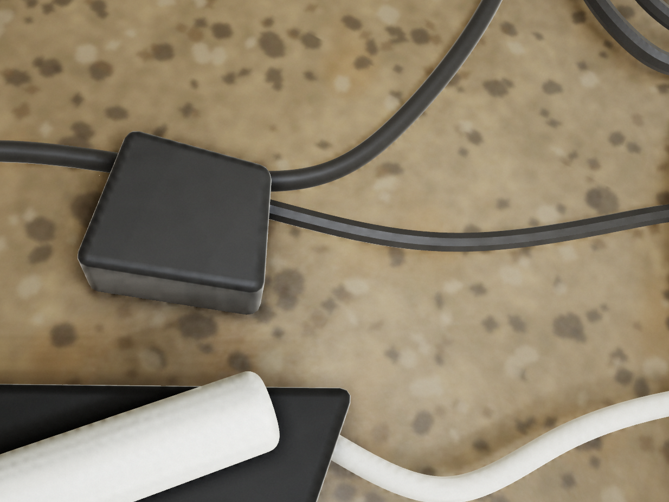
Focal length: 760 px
Is the small black block at pixel (x=148, y=203) or the point at (x=499, y=66) the nearer one?
Options: the point at (x=499, y=66) | the small black block at pixel (x=148, y=203)
Answer: the small black block at pixel (x=148, y=203)
Which of the point at (x=500, y=317) and the point at (x=34, y=420) is the camera farther from?
Options: the point at (x=500, y=317) | the point at (x=34, y=420)
Answer: the point at (x=500, y=317)
Estimate the camera's range to the point at (x=477, y=354).
Options: 21.4 cm | 7.2 cm | 12.4 cm
Answer: 21.4 cm
